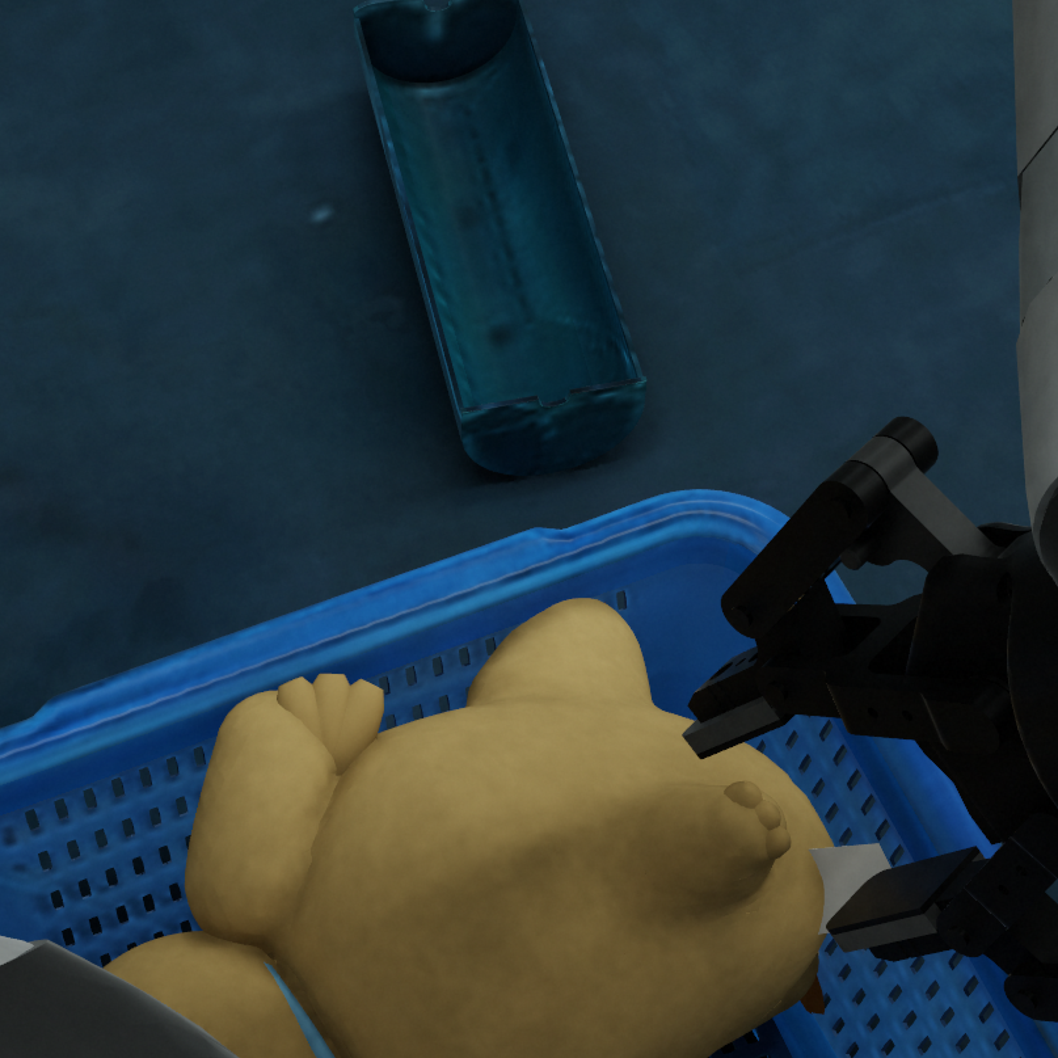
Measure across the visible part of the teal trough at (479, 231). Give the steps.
Physical size ≈ 6.0 cm
Edge pixels: (410, 250), (587, 203)
Size in pixels = √((587 - 410)² + (250 - 203)²) = 183 px
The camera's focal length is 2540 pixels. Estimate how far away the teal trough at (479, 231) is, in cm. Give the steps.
Depth = focal length · physical size / size in pixels = 2540 · 6.0 / 183 = 83.3 cm
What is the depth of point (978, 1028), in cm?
61.4
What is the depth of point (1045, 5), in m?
0.315
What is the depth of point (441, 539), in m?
0.784
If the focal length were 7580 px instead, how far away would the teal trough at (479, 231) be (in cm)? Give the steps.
Depth = focal length · physical size / size in pixels = 7580 · 6.0 / 183 = 248.5 cm
